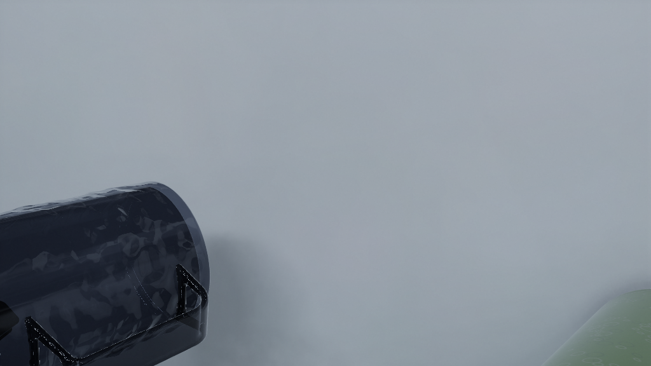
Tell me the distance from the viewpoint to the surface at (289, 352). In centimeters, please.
about 40.9 centimeters
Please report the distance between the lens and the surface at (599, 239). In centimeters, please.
about 31.9 centimeters
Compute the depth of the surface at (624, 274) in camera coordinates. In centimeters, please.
about 31.5 centimeters
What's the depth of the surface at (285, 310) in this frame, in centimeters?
about 40.9 centimeters
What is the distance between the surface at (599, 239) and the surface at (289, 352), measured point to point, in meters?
about 0.176 meters
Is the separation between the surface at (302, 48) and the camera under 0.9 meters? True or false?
true
